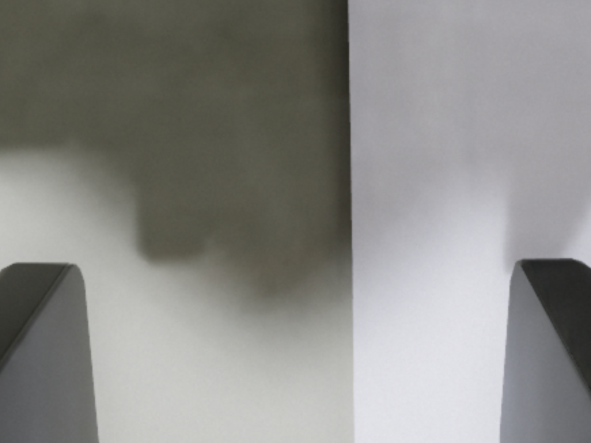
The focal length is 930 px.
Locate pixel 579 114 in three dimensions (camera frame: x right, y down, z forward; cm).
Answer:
(3.1, -1.1, 9.9)

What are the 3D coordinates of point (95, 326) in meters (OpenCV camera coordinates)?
(-0.024, 0.012, 0.111)

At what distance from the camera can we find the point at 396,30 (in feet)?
0.315

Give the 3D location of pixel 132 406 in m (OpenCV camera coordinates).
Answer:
(-0.020, 0.023, 0.114)

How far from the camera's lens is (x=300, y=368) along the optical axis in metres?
0.112

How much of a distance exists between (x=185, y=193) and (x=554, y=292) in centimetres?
5.1

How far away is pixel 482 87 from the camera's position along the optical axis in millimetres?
98

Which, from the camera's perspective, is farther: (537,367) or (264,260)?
(264,260)

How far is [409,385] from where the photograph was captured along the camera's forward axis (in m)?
0.110

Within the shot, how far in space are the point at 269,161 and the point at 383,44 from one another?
19 millimetres

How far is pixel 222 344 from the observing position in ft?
0.365

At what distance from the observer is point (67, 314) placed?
0.074 meters

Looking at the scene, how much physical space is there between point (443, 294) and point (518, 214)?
0.041 feet

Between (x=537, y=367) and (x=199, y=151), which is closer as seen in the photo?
(x=537, y=367)

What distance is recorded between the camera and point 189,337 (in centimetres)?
11.1

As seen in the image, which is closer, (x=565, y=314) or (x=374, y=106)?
(x=565, y=314)

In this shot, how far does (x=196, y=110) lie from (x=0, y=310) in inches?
1.66

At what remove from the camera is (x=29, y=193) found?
107 millimetres

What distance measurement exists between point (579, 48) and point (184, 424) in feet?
0.209

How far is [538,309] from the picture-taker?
67 millimetres
